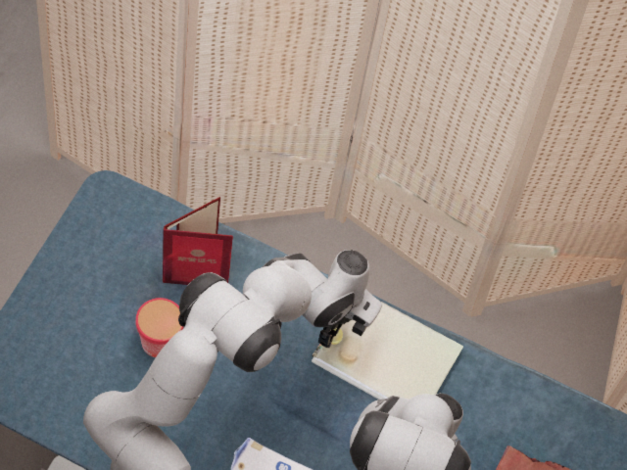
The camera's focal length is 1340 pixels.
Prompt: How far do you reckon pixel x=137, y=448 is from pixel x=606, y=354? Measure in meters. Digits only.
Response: 1.96

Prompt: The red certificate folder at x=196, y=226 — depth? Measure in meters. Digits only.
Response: 3.14

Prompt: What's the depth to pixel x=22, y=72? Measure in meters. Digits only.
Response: 4.45

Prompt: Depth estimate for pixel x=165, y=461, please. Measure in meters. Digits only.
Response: 2.60

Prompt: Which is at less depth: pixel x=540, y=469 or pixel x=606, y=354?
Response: pixel x=540, y=469

